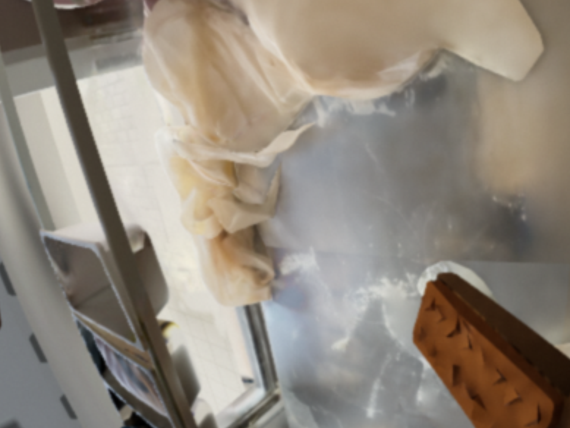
Determine whether point [544, 384] is located at a distance greater than 2 cm from the camera. Answer yes or no. yes
What's the z-distance of point [230, 236] from the camera? Answer in cm. The depth is 75.3 cm.
what's the real distance point [230, 236] to point [516, 24]
Answer in cm. Somewhere around 57.1 cm.
Tell me how far into the scene point [475, 28] sits, measured from the camera. Answer in cm. It's about 39.0 cm away.
Could you tell me how far apart point [413, 25] and point [544, 384] really are? Answer in cm. I get 43.9 cm.
How far is point [413, 25] from where the picture was taken? Answer in cm. Depth: 40.6 cm.
